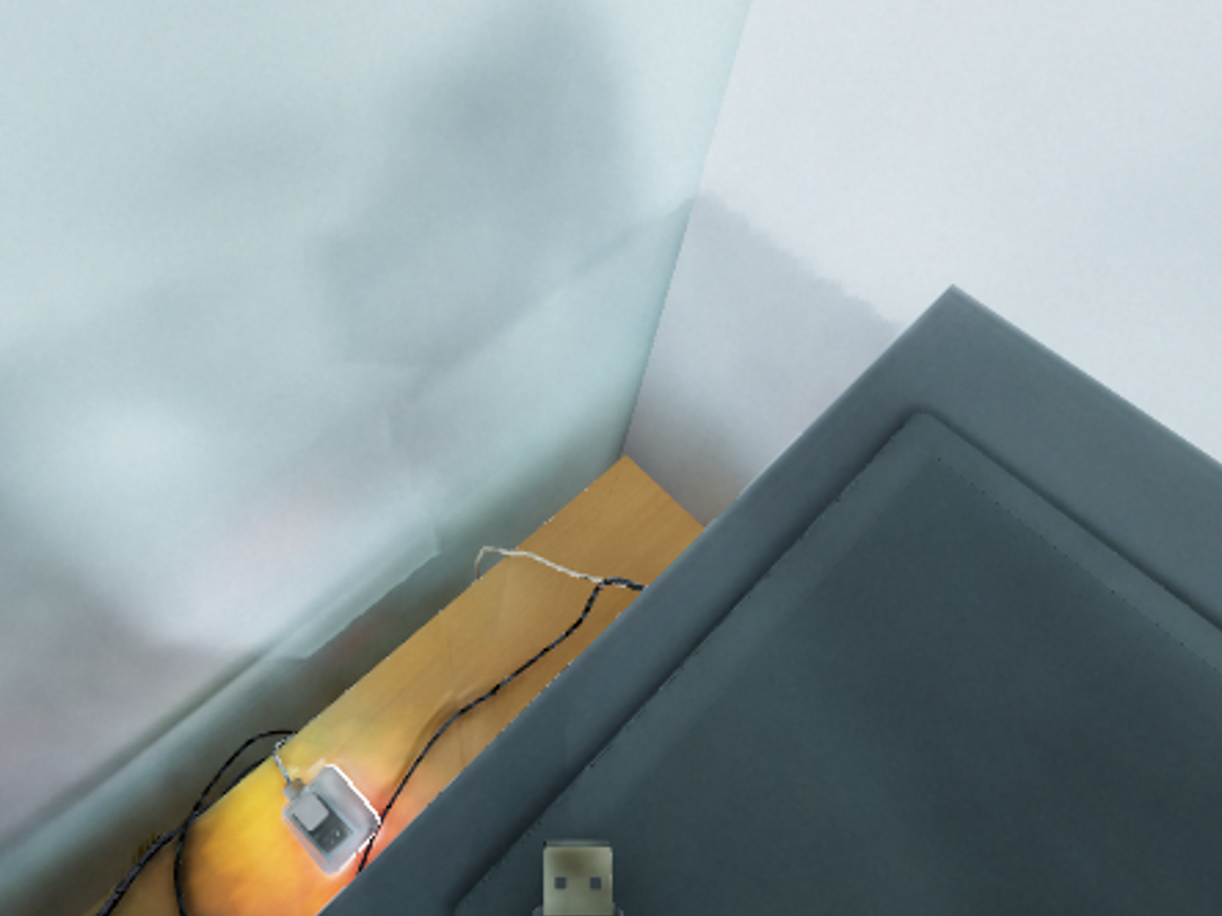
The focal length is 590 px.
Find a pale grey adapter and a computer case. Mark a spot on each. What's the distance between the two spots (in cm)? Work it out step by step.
Pale grey adapter: pixel (346, 829), depth ≈ 44.0 cm
Computer case: pixel (1201, 550), depth ≈ 17.6 cm
Gap in the image plane ≈ 41.7 cm
Depth gap = 44.0 - 17.6 = 26.4 cm
Total distance = sqrt(gap in the image plane^2 + depth gap^2) = sqrt(41.7^2 + 26.4^2) = 49.4 cm
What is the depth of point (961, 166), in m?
0.321
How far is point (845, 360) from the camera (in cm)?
46.2
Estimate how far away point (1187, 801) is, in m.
0.148
